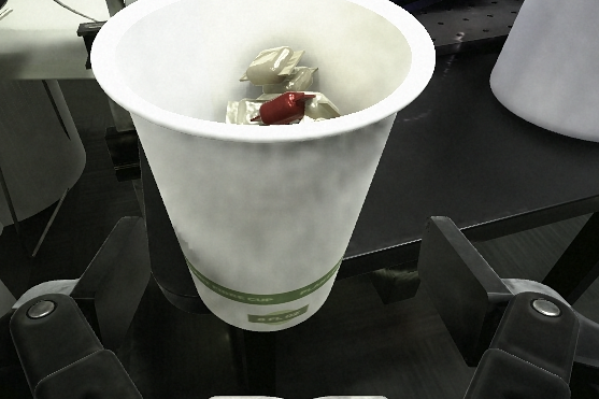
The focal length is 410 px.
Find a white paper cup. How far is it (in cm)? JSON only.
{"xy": [218, 95], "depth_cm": 16.2}
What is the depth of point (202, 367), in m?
1.021
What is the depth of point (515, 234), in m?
1.322
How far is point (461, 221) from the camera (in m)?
0.203
